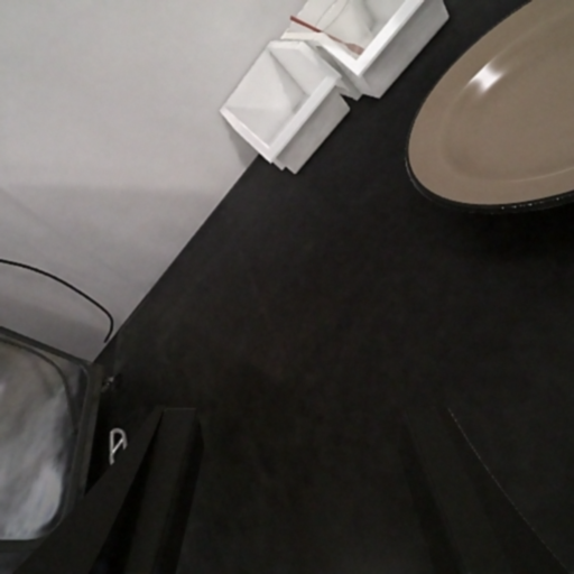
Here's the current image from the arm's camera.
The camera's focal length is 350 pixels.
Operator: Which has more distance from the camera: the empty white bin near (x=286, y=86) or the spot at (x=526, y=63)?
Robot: the empty white bin near (x=286, y=86)
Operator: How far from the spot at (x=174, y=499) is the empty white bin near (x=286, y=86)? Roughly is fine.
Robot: roughly 77 centimetres
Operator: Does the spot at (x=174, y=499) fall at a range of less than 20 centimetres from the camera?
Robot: yes
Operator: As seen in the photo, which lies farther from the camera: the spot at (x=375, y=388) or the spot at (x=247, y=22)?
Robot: the spot at (x=247, y=22)
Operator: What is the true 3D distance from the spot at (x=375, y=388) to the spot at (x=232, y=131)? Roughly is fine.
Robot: roughly 62 centimetres
